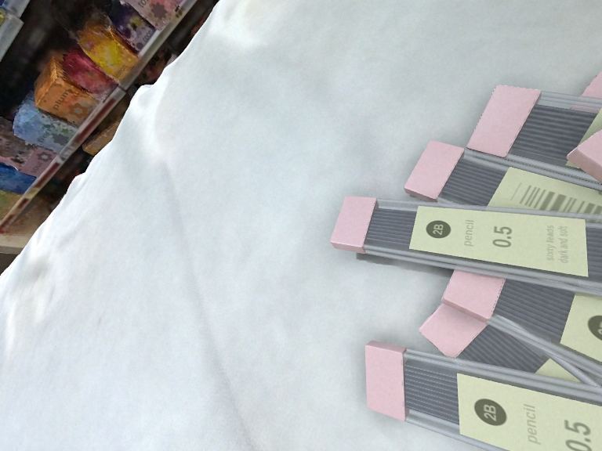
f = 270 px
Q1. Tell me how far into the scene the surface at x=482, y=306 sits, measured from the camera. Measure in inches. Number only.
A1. 2.6

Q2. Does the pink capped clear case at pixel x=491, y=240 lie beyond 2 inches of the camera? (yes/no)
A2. Yes

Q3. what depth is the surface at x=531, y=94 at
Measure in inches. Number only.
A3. 2.8

